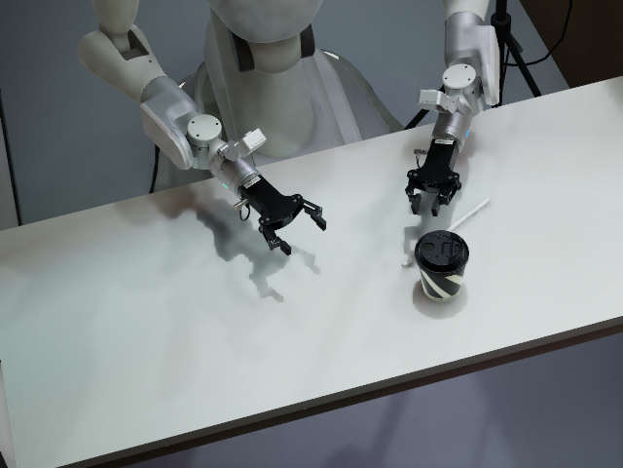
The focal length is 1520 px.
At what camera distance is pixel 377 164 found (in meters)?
2.722

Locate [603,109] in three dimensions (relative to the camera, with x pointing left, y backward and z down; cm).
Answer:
(-53.2, -276.7, -22.7)

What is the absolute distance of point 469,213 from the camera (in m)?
2.631

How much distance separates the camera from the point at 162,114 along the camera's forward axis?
261.8 centimetres

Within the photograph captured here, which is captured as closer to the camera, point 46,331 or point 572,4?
point 46,331

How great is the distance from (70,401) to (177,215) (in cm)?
40.5

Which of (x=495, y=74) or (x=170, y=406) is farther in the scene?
(x=495, y=74)

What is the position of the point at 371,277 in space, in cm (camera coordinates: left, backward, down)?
(-10.2, -257.1, 7.3)

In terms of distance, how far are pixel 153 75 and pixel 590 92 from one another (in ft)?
2.632

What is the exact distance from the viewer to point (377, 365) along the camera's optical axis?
8.082ft

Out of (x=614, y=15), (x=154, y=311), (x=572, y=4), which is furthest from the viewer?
(x=572, y=4)

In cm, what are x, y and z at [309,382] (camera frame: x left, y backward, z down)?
(0.4, -245.1, 24.0)

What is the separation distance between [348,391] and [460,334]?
0.209 m

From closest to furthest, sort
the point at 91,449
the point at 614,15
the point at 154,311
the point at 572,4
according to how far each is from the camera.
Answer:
1. the point at 91,449
2. the point at 154,311
3. the point at 614,15
4. the point at 572,4

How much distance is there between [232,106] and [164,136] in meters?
0.665

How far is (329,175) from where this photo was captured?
2.714m

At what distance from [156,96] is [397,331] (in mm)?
597

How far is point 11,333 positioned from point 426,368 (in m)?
0.700

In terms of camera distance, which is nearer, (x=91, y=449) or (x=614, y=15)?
(x=91, y=449)

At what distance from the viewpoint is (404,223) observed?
2636 mm

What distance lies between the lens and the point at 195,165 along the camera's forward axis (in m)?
2.618

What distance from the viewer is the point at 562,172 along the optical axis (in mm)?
2684

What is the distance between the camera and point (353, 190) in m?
2.689
